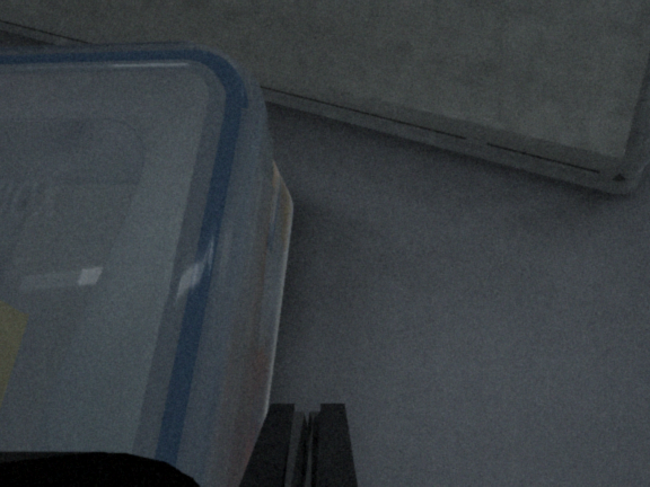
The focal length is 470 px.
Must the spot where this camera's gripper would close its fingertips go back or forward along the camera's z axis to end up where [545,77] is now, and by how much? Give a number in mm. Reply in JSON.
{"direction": "forward", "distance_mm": 72}

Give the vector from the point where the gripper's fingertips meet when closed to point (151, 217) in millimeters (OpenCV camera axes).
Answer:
(-34, -43, 14)

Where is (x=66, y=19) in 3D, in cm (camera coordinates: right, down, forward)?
(-11.3, -9.8, 21.0)

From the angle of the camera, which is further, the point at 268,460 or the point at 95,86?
the point at 95,86

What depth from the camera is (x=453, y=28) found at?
0.572ft

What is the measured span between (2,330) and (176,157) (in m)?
0.050

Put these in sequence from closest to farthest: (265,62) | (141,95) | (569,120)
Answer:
(141,95), (569,120), (265,62)

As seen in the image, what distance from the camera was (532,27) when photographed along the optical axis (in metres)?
0.169

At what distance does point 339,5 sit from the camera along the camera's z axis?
188 millimetres

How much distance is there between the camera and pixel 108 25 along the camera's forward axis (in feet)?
0.672

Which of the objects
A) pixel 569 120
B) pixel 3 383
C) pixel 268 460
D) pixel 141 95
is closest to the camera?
pixel 268 460

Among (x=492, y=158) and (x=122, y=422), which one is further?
(x=492, y=158)

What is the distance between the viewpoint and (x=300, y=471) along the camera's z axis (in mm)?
74

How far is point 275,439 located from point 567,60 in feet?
0.515

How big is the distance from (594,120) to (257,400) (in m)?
0.138

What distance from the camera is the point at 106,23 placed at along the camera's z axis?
0.674 ft

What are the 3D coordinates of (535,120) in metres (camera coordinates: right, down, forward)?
(0.070, -0.041, 0.155)

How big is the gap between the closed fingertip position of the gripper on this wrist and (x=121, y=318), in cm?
4.4

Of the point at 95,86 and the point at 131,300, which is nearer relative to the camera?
the point at 131,300

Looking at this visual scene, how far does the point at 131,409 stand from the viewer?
89 millimetres

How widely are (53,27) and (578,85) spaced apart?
22.0 cm

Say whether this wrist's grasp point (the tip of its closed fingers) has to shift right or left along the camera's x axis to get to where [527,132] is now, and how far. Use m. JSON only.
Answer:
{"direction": "right", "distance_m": 0.070}

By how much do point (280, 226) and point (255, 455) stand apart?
0.090m

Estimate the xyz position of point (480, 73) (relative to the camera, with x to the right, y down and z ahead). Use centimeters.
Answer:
(5.5, -6.0, 16.5)

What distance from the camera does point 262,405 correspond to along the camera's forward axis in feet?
0.466

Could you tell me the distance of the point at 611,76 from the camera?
156 mm

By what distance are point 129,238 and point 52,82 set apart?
53 mm
